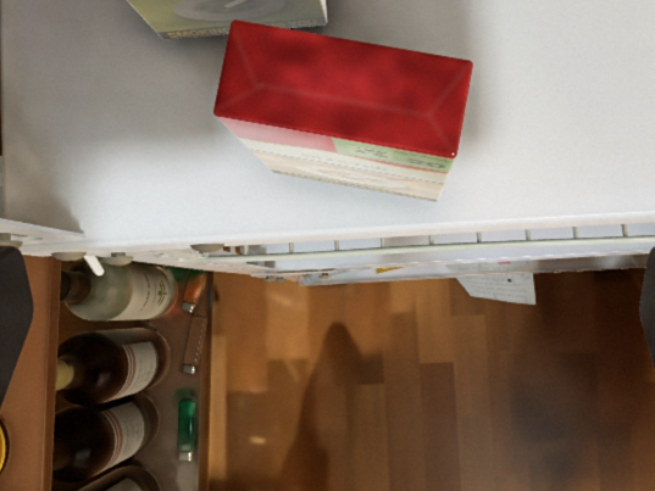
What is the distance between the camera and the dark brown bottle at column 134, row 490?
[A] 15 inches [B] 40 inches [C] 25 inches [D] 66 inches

[B] 40 inches

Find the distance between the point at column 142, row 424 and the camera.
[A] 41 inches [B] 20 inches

[A] 41 inches

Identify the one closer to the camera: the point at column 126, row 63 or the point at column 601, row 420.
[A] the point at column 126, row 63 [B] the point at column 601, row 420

[A] the point at column 126, row 63

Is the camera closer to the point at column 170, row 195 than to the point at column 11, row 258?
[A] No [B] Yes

[A] No

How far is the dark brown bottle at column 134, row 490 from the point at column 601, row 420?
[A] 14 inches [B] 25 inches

[B] 25 inches

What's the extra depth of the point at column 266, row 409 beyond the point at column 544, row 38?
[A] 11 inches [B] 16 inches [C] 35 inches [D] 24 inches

[C] 35 inches

